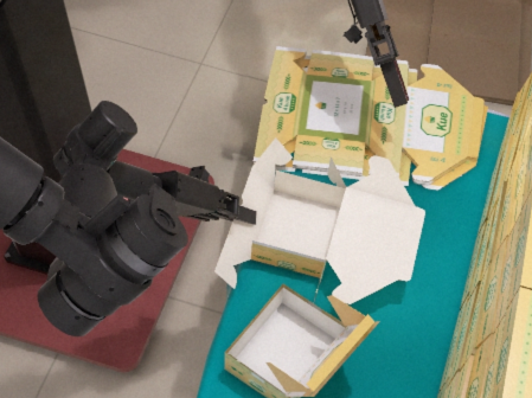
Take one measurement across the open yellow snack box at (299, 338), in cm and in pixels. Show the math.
Physical size ≈ 19.0 cm
Opposite edges: (256, 390), (335, 297)
Size in pixels = √((335 − 256)² + (390 − 297)²) = 122 px
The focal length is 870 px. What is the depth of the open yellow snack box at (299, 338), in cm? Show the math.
Distance from the camera = focal length × physical size / size in pixels = 870 × 19.0 / 122 = 135.5 cm
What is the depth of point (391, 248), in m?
1.397
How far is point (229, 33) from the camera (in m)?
2.145
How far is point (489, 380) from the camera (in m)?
1.038
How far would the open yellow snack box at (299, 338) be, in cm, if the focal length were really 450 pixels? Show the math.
Distance from the camera = focal length × physical size / size in pixels = 450 × 19.0 / 122 = 70.1 cm
